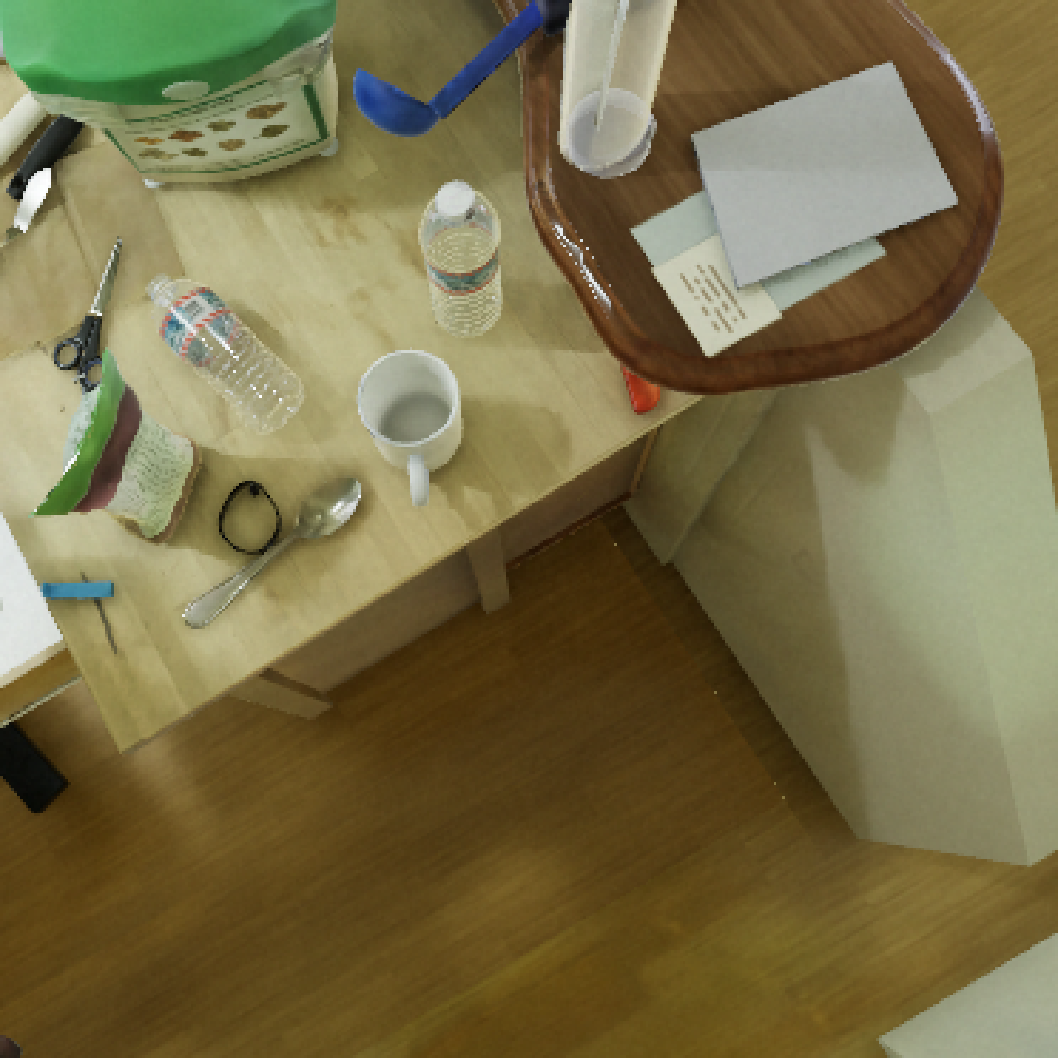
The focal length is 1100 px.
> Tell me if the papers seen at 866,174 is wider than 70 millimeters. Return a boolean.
true
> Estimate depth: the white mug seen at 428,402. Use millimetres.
approx. 974 millimeters
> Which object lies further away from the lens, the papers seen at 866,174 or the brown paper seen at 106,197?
the brown paper
